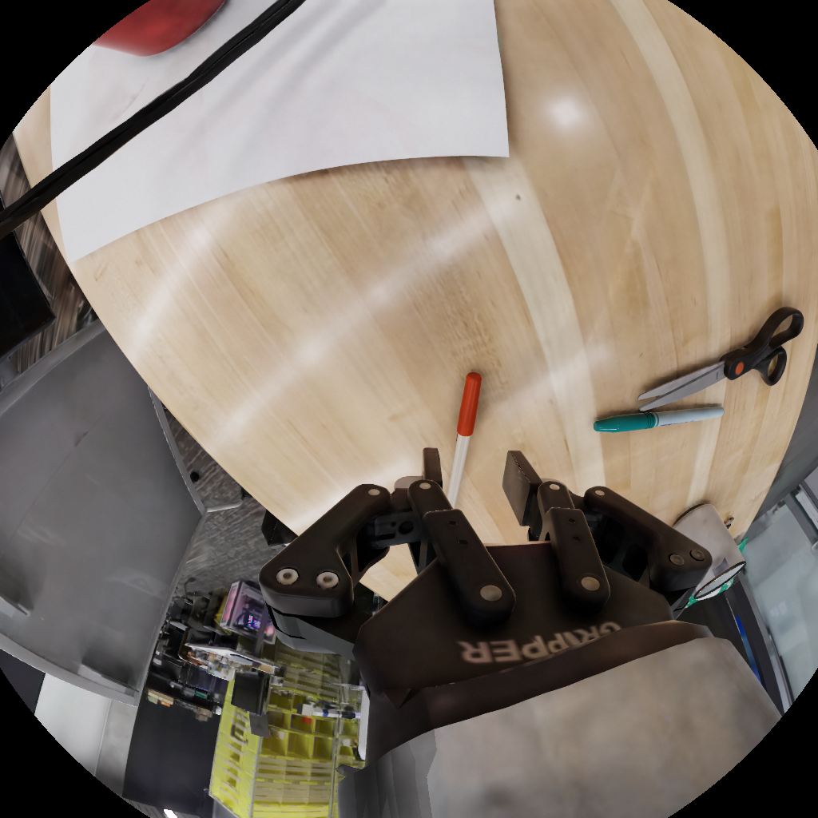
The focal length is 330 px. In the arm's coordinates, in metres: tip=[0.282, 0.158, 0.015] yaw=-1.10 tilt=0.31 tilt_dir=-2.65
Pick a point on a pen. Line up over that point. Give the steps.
Pen: pixel (456, 465)
Going straight down, the gripper lands at: (462, 415)
Error right in the image ≈ 0.001 m
Error up in the image ≈ -0.043 m
Image right, in the arm's axes = (cos(yaw), sin(yaw)) = (cos(-1.10), sin(-1.10)) = (0.454, -0.891)
Image up, in the arm's axes = (-sin(yaw), cos(yaw)) = (0.891, 0.454)
Move = error right × image right + error up × image up = 0.001 × (0.454, -0.891) + (-0.043) × (0.891, 0.454) = (-0.038, -0.020) m
New position = tip + move = (0.282, 0.158) + (-0.038, -0.020) = (0.244, 0.138) m
Length of the move = √((-0.038)² + (-0.020)²) = 0.043 m
Lined up before moving (within 0.02 m)? 0.043 ≥ 0.02, so no
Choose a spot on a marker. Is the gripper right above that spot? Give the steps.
Marker: pixel (669, 418)
Going straight down, the gripper lands at: (462, 415)
Error right in the image ≈ 0.162 m
Error up in the image ≈ 0.005 m
Image right, in the arm's axes = (cos(yaw), sin(yaw)) = (cos(-1.10), sin(-1.10)) = (0.454, -0.891)
Image up, in the arm's axes = (-sin(yaw), cos(yaw)) = (0.891, 0.454)
Move = error right × image right + error up × image up = 0.162 × (0.454, -0.891) + 0.005 × (0.891, 0.454) = (0.078, -0.142) m
New position = tip + move = (0.282, 0.158) + (0.078, -0.142) = (0.360, 0.016) m
Length of the move = √(0.078² + (-0.142)²) = 0.162 m
Lined up (within 0.02 m)? 0.162 ≥ 0.02, so no
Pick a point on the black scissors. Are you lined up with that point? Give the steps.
Black scissors: pixel (756, 359)
Going straight down, the gripper lands at: (462, 415)
Error right in the image ≈ 0.234 m
Error up in the image ≈ 0.068 m
Image right, in the arm's axes = (cos(yaw), sin(yaw)) = (cos(-1.10), sin(-1.10)) = (0.454, -0.891)
Image up, in the arm's axes = (-sin(yaw), cos(yaw)) = (0.891, 0.454)
Move = error right × image right + error up × image up = 0.234 × (0.454, -0.891) + 0.068 × (0.891, 0.454) = (0.167, -0.178) m
New position = tip + move = (0.282, 0.158) + (0.167, -0.178) = (0.449, -0.020) m
Length of the move = √(0.167² + (-0.178)²) = 0.244 m
Lined up (within 0.02 m)? 0.244 ≥ 0.02, so no
